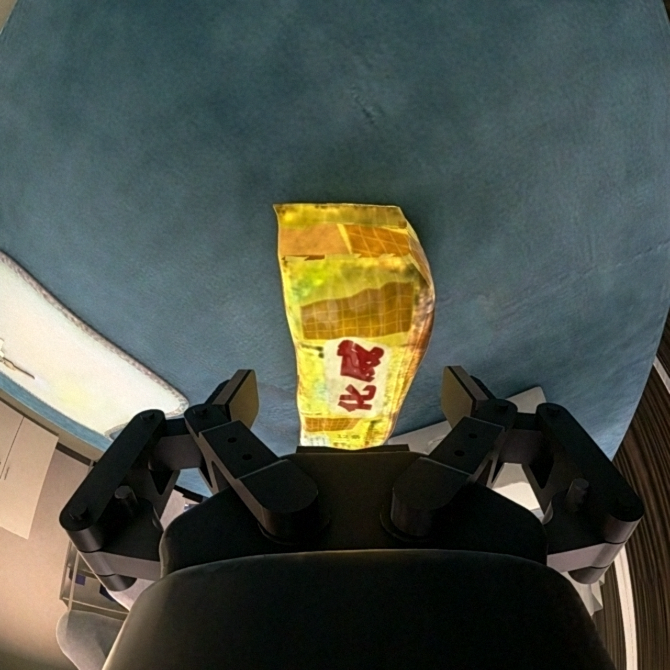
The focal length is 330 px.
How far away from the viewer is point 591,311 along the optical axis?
17.7 centimetres

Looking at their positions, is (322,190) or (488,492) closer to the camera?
(488,492)

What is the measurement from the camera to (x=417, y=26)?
79 mm

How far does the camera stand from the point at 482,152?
4.50 inches

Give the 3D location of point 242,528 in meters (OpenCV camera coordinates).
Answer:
(-0.019, 0.039, 0.058)

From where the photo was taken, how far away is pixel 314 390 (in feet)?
0.542

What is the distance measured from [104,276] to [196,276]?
0.210 feet

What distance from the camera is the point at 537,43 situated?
2.94 inches

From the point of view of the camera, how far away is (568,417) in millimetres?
89

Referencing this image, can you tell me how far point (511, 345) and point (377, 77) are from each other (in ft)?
0.592

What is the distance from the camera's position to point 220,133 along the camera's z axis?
11.2cm

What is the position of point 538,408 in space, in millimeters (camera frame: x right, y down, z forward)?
(69, 25, 97)

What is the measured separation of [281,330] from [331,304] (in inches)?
3.23

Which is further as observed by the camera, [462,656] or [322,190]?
[322,190]

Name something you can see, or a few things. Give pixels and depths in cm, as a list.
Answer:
- yellow snack package (349, 288): 11.8 cm

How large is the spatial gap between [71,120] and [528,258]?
23.6cm

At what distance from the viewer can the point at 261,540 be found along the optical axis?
0.182ft

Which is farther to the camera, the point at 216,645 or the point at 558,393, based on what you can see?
the point at 558,393
